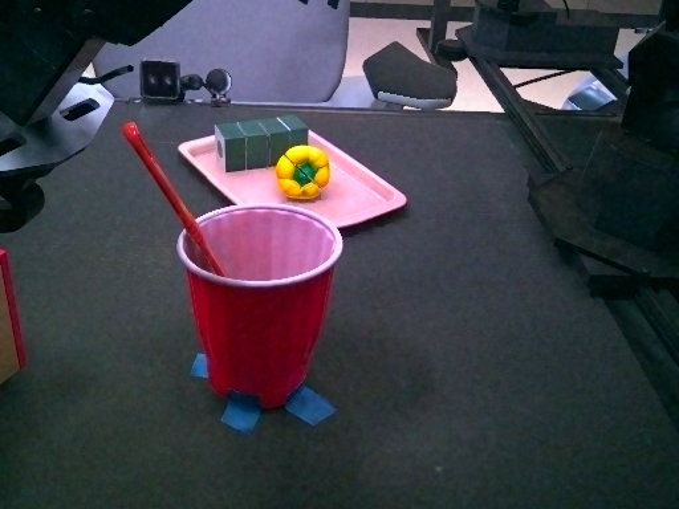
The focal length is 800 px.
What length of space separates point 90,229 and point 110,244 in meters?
0.032

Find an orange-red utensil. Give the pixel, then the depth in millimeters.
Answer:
(131,134), 442 millimeters

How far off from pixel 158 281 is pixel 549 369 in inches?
12.16

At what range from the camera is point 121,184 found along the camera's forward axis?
77.3 centimetres

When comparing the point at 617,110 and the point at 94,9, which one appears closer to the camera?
the point at 94,9

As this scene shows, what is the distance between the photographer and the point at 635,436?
52.2 centimetres

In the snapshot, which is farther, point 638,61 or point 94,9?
point 638,61

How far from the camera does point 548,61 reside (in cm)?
110.7

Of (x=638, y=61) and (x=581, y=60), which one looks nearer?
(x=638, y=61)

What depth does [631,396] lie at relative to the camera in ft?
1.819

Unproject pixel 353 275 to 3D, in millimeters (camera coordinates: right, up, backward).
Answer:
(12, -17, -664)

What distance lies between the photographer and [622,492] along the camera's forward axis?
48.1 cm

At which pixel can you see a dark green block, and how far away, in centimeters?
(292,122), 82.4 centimeters

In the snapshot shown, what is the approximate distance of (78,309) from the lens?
0.600 metres

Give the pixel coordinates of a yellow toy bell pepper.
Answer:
[300,154]

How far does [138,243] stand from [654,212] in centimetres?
43.2

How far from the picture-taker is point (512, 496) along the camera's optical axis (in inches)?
18.61

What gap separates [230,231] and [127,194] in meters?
0.267

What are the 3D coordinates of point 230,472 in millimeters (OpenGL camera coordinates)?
(-65, -130, -474)

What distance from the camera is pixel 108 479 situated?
46.4 cm
